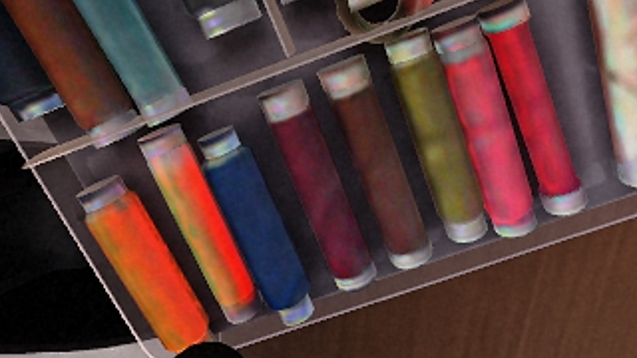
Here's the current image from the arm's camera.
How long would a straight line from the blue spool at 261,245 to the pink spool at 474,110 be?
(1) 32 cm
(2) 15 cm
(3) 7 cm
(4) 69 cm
3
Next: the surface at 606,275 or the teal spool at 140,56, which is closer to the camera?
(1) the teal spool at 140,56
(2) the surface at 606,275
1
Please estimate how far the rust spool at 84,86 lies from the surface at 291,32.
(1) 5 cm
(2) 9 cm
1
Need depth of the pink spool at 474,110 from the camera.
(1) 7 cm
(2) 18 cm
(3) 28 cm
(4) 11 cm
4
